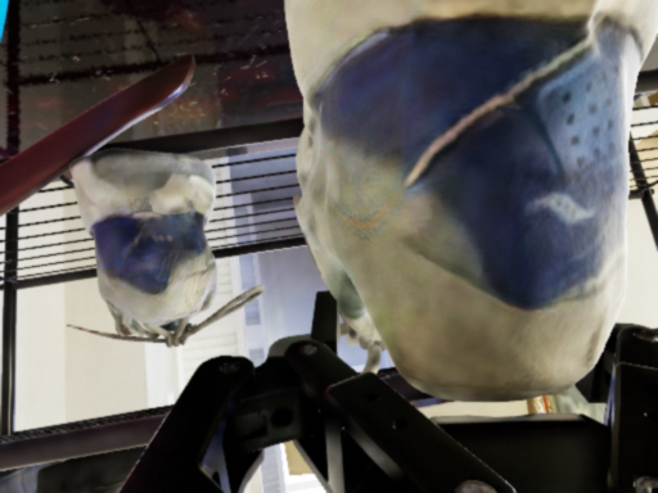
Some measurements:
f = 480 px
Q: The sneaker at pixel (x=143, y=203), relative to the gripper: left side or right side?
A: left
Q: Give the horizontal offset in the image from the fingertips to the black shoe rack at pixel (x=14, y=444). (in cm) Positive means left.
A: 21.0
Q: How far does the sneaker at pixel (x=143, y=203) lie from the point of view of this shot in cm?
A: 27.4
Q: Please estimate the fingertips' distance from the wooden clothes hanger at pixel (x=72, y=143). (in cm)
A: 24.0
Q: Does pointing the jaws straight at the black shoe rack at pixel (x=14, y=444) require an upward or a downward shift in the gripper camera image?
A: down
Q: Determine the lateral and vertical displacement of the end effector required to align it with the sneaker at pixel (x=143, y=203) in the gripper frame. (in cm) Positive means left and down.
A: [14.7, -1.1]
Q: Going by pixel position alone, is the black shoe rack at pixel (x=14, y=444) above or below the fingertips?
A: below
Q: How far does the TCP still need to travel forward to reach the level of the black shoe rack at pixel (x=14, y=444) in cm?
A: 5.5
